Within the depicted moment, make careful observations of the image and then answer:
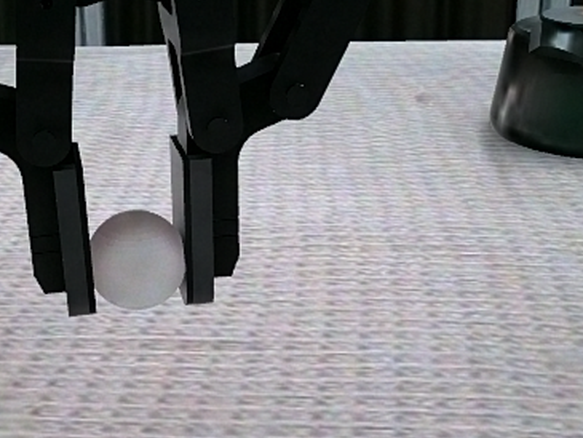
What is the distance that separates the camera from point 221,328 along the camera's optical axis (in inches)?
13.52

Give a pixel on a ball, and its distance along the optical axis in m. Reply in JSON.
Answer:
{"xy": [122, 274], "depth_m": 0.235}

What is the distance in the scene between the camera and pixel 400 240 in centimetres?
41.3

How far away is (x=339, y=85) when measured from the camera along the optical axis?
25.76 inches

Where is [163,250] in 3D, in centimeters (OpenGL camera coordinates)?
(-2.9, -0.7, -23.8)

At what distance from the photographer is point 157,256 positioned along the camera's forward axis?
0.777 ft

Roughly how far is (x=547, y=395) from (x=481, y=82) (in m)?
0.373

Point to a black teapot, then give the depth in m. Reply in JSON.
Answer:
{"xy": [547, 72], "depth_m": 0.507}

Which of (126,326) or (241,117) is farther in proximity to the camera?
(126,326)

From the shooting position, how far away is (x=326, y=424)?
293mm

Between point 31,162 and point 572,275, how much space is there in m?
0.226

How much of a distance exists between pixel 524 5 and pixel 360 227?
85.7 cm

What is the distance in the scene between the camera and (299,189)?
473mm

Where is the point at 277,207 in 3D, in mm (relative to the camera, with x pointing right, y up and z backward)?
(-6, 5, -448)

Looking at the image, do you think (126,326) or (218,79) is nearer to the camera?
(218,79)

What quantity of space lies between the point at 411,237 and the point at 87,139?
0.686 feet

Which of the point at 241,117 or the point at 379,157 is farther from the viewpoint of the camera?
the point at 379,157

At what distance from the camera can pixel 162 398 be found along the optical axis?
0.303 metres

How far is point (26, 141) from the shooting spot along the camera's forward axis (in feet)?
0.731
